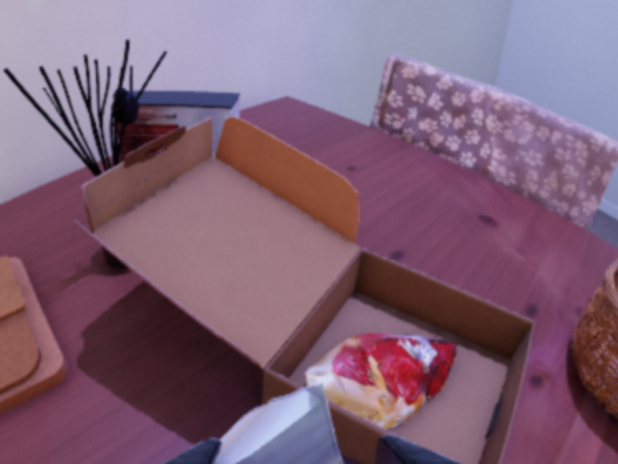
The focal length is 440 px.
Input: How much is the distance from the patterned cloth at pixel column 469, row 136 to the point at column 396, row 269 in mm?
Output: 446mm
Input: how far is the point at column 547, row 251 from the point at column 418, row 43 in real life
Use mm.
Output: 1187mm
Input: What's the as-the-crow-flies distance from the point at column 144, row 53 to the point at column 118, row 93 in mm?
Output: 431mm
